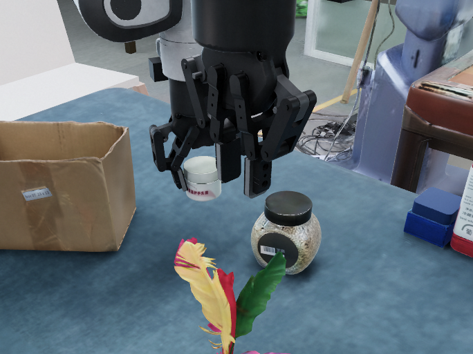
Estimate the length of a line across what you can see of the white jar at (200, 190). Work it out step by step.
Real span ≈ 4.8 cm
Opposite edges: (188, 190), (221, 190)
Apparent span = 221 − 188 = 33 px
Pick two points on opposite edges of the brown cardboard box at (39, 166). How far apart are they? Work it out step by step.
Real span ≈ 20.6 cm
Opposite edges: (39, 121), (39, 250)
Apparent span = 250 − 121 = 129 px
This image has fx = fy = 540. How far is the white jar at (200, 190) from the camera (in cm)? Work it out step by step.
Depth = focal length × real span / apparent span = 540 × 4.8 / 33 = 78.5 cm
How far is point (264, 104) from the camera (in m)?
0.40
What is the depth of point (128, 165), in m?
0.85
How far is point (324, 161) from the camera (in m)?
1.04
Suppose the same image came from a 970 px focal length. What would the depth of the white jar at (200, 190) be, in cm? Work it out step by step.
Depth = focal length × real span / apparent span = 970 × 4.8 / 33 = 141.1 cm
